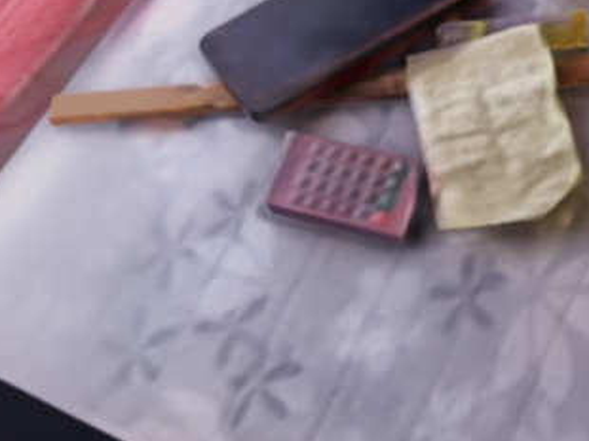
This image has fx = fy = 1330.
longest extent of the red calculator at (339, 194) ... 83 mm
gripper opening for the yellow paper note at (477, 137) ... 80 mm
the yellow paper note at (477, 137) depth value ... 716 mm
